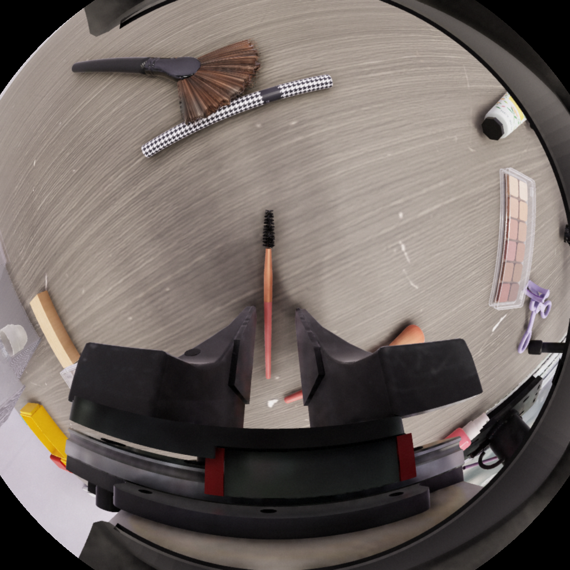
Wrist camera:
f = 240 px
| the fan makeup brush at (216, 72)–the houndstooth stick at (170, 134) distance | 2.0 inches. |
| the wooden block at (48, 323) depth value | 5.4 inches. |
| sensor-to-fan makeup brush at (216, 72) distance | 3.9 inches. |
| depth at the spoolie brush at (268, 281) | 5.6 inches. |
